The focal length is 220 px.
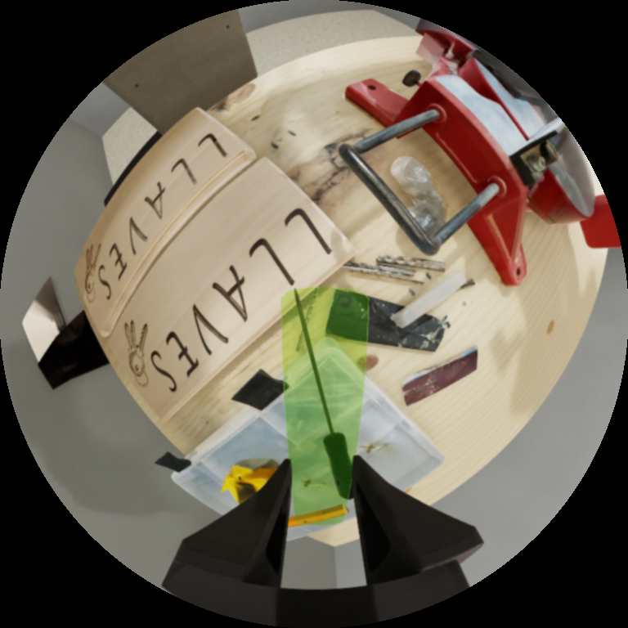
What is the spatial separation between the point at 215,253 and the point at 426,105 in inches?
9.20

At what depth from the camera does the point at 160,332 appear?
0.182 metres

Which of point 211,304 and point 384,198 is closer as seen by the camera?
point 384,198

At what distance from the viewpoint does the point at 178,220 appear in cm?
17.3

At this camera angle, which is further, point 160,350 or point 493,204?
point 160,350

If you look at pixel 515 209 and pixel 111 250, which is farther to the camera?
pixel 111 250

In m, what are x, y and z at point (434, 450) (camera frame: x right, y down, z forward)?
(0.124, 0.140, 0.168)

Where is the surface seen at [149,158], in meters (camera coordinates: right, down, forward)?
(-0.195, -0.184, 0.156)

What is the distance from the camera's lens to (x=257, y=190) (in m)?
0.165

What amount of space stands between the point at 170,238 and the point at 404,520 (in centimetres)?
26.8

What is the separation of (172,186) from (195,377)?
0.196 metres

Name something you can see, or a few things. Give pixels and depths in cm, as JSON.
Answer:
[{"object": "maroon strip", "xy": [437, 380], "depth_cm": 20.1}, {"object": "wooden sign", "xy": [265, 250], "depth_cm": 17.1}, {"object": "red mitre saw", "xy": [468, 132], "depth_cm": 10.0}, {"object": "green plastic ruler", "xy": [323, 326], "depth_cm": 8.3}]

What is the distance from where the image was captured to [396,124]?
0.107m

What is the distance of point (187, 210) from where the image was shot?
0.563 ft

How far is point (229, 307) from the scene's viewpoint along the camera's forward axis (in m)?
0.177

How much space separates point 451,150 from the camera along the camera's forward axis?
12.8 centimetres

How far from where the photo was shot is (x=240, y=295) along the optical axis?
17.6 cm

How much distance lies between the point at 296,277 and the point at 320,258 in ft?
0.082
